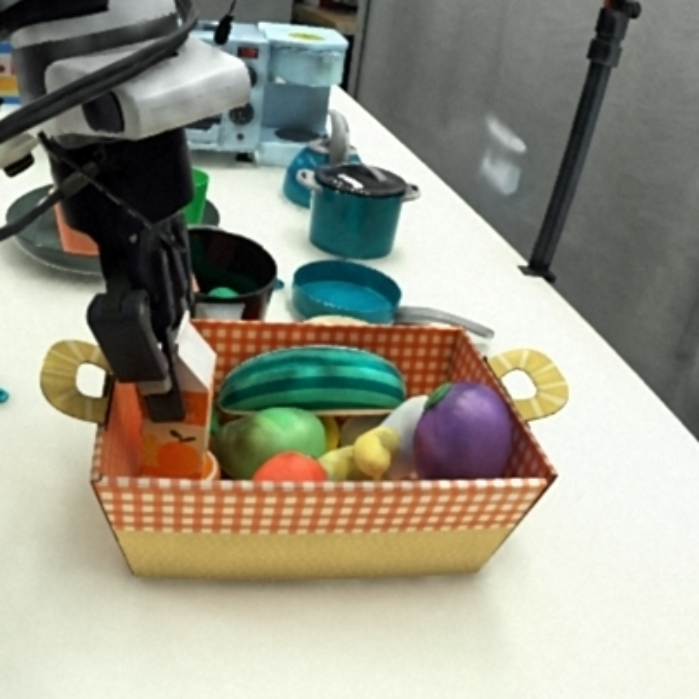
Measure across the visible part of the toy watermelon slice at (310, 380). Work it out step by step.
True size ≈ 12.5 cm
Endpoints: (224, 380), (404, 380)
Size in the image = 404 - 224 = 180 px
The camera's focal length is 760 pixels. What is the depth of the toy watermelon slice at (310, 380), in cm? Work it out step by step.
Distance = focal length · true size / size in the image = 760 · 12.5 / 180 = 52.8 cm
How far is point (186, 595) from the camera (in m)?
0.434
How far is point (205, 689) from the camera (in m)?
0.376
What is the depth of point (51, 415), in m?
0.576
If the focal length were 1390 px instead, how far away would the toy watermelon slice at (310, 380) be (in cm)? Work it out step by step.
Distance = focal length · true size / size in the image = 1390 · 12.5 / 180 = 96.5 cm
